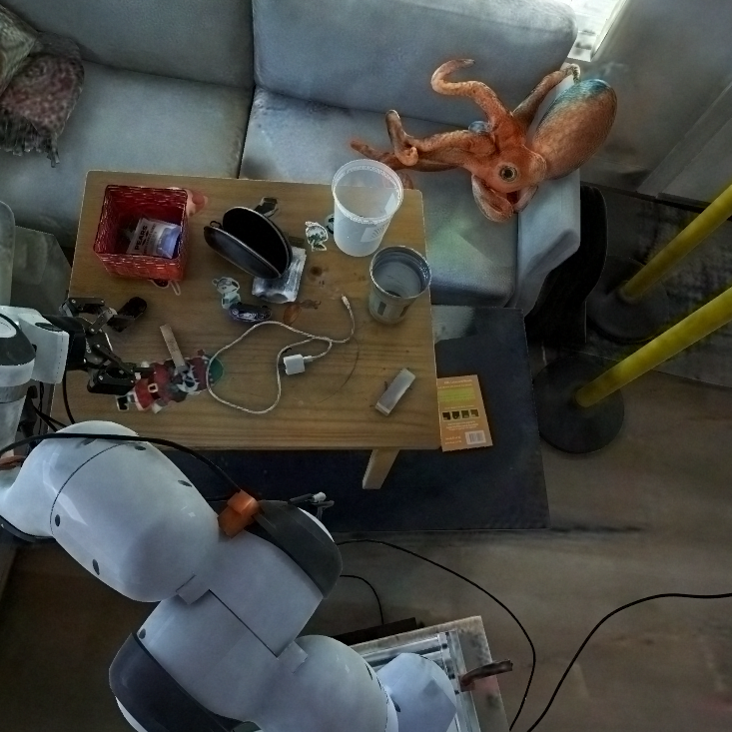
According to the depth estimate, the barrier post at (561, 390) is 2.08 m from the camera.
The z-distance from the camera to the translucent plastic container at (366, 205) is 1.13 m.
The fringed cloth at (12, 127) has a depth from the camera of 1.72 m.
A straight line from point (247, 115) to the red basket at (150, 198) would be 1.01 m long.
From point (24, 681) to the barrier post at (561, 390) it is 1.76 m.
